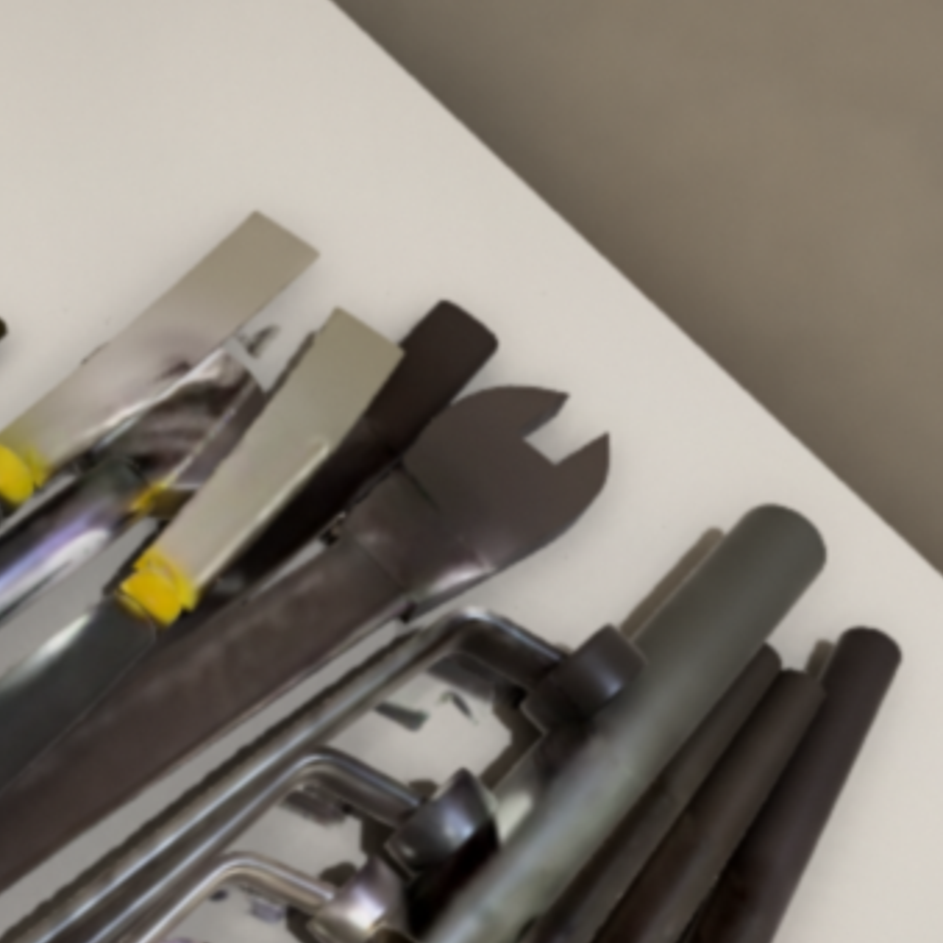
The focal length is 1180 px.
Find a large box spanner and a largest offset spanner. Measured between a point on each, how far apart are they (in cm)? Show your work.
Large box spanner: pixel (732, 593), depth ≈ 29.3 cm
Largest offset spanner: pixel (602, 669), depth ≈ 26.8 cm
Gap across the image ≈ 4.1 cm
Depth gap = 29.3 - 26.8 = 2.5 cm
Distance = sqrt(gap across the image^2 + depth gap^2) = sqrt(4.1^2 + 2.5^2) = 4.8 cm
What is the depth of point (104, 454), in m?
0.27
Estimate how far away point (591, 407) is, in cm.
34.3
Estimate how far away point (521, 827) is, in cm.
24.9
